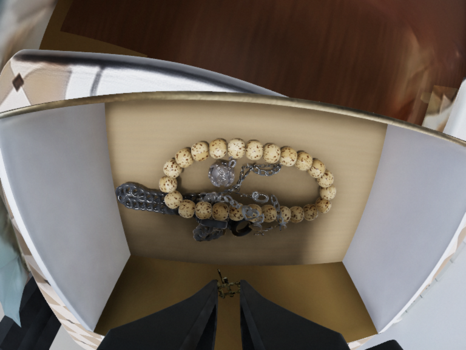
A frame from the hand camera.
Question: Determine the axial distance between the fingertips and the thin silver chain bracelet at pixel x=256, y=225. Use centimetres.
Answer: 1.3 centimetres

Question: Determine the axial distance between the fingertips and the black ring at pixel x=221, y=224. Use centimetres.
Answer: 0.9 centimetres

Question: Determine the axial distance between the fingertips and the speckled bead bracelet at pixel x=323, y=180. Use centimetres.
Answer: 0.8 centimetres

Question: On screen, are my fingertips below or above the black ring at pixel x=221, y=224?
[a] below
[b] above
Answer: [a] below

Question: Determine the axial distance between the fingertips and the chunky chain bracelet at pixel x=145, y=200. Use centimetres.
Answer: 1.7 centimetres

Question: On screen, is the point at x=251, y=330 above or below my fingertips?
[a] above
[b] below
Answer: [b] below

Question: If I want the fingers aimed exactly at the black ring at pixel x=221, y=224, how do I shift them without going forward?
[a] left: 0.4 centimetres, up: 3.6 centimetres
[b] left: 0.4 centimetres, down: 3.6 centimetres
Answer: [a] left: 0.4 centimetres, up: 3.6 centimetres

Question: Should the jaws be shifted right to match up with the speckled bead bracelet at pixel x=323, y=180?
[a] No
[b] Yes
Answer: [b] Yes

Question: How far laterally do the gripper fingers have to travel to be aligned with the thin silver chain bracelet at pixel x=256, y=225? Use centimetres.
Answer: right: 1.6 centimetres

